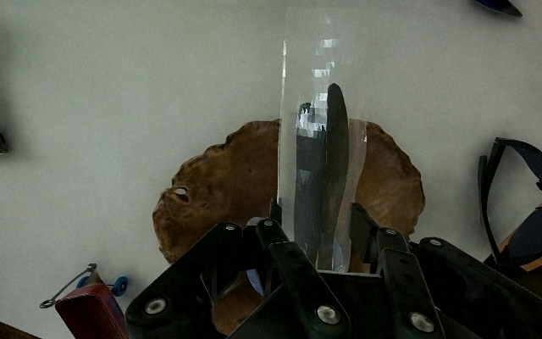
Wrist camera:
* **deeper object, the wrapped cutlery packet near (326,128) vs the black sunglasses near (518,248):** the black sunglasses
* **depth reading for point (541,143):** 23.4 centimetres
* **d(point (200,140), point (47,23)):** 16.5 centimetres
